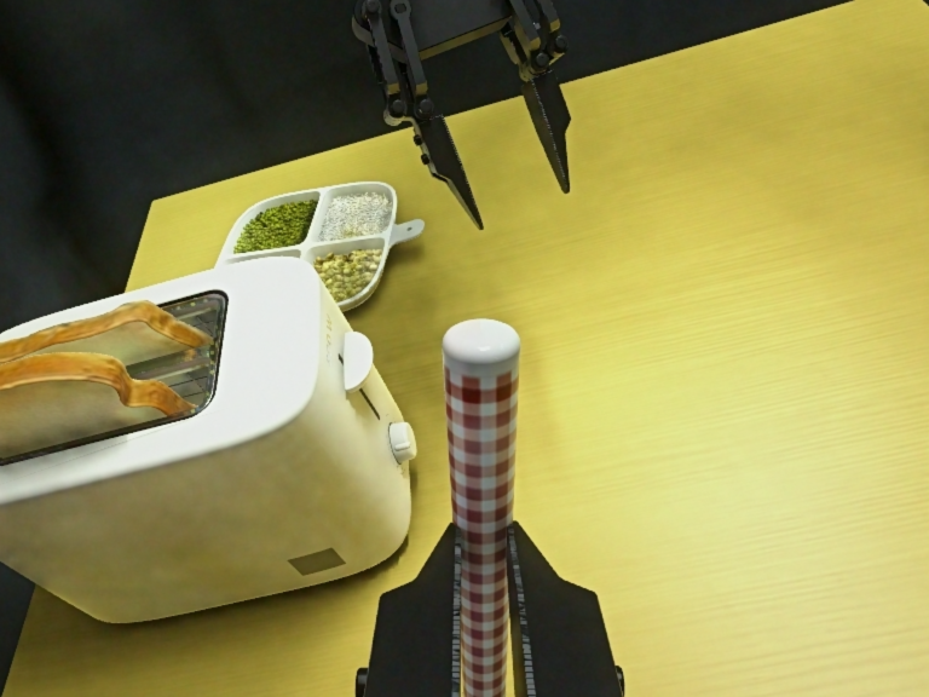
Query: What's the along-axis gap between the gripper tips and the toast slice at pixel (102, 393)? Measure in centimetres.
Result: 18.8 cm.
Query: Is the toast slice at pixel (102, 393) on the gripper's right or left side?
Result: Left.
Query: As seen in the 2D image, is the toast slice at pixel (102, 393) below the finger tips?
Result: No.
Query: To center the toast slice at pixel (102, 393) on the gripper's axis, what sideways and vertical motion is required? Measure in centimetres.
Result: 17.3 cm left, then 4.9 cm down.
